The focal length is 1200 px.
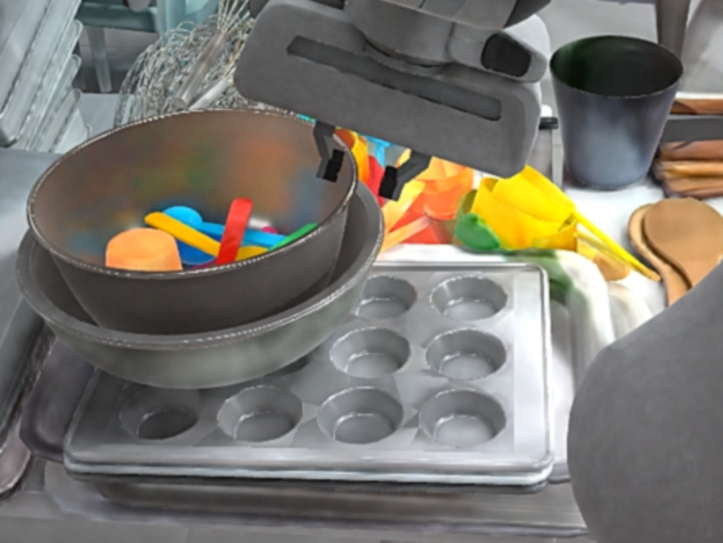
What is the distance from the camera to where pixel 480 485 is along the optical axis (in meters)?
0.788

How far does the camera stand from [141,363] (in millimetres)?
776

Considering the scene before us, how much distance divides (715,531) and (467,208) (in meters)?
0.684

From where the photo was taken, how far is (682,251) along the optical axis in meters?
1.053

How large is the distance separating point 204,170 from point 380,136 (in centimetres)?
20.9

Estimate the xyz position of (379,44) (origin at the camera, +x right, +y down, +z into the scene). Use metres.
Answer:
(0.011, -0.141, 0.743)

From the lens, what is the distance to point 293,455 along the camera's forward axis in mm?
799

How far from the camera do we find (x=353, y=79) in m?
0.767

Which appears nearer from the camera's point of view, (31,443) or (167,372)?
(167,372)

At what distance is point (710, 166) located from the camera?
1153mm

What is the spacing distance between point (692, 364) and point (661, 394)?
0.014 m

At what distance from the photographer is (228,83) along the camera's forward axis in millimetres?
1118

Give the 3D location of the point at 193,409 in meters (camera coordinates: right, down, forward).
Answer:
(-0.120, 0.098, 0.863)

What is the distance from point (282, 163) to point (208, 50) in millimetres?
237

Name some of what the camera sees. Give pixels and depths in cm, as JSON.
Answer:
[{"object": "wooden handled utensil", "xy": [711, 186], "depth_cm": 114.3}, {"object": "steel bowl", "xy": [224, 367], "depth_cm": 78.0}, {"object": "dark tapered container", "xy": [604, 87], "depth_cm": 120.1}]

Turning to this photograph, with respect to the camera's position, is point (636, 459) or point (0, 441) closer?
point (636, 459)

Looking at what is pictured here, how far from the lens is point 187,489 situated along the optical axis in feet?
2.812

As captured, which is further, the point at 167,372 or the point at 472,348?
the point at 472,348
